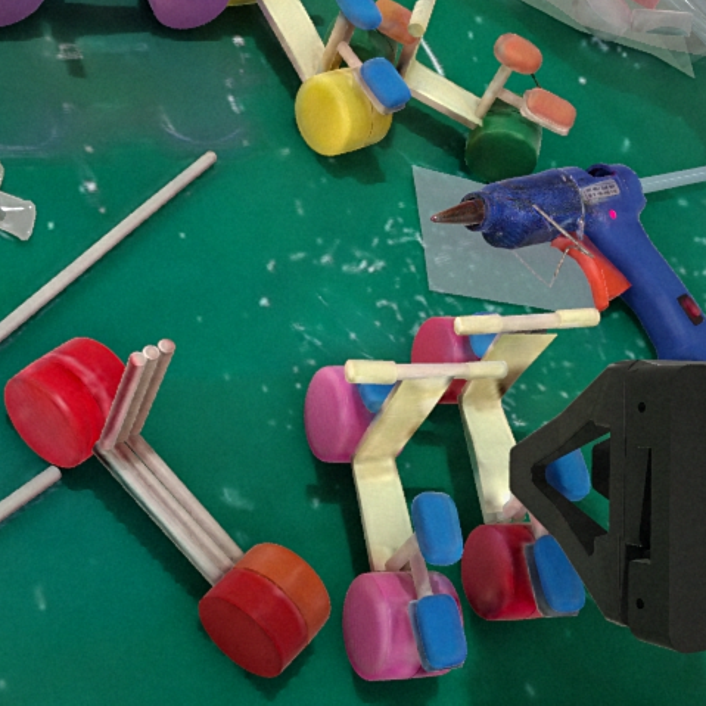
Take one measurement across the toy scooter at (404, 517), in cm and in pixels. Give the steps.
Real size ≈ 9.6 cm
Opposite edges: (402, 679), (406, 364)
Size in pixels = √((406 − 402)² + (679 − 364)²) = 315 px
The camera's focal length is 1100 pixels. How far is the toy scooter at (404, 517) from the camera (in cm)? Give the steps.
Distance = focal length × real size ÷ size in pixels = 1100 × 9.6 ÷ 315 = 33.5 cm
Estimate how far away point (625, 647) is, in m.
0.410
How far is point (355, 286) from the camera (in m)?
0.431
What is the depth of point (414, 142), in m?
0.488
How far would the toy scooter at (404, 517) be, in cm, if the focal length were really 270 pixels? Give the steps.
Distance = focal length × real size ÷ size in pixels = 270 × 9.6 ÷ 315 = 8.2 cm
